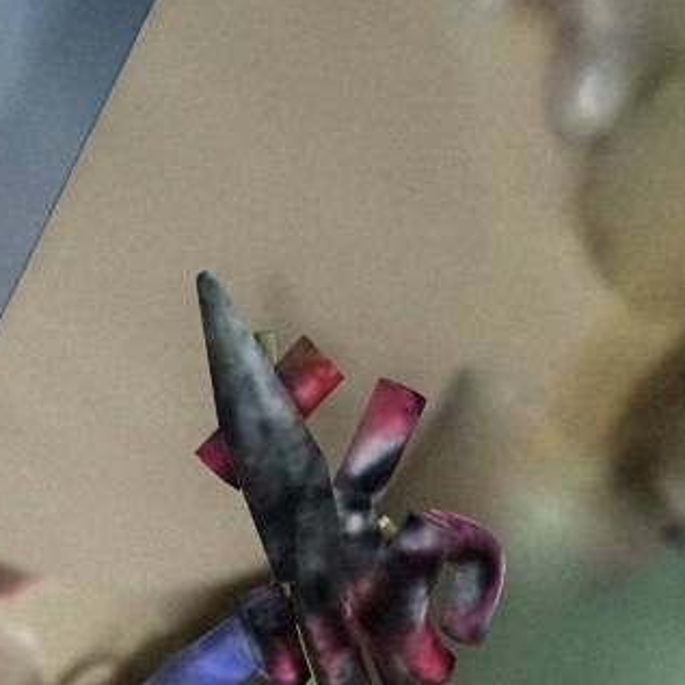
Question: Range to the point at (290, 614)?
Answer: roughly 0.114 m

Question: What is the depth value of the pliers at (275, 444)?
Answer: roughly 0.096 m

Question: What's the depth to the point at (96, 83)?
Answer: roughly 0.125 m

Question: The point at (303, 536) or the point at (439, 515), farther from camera?
Answer: the point at (439, 515)

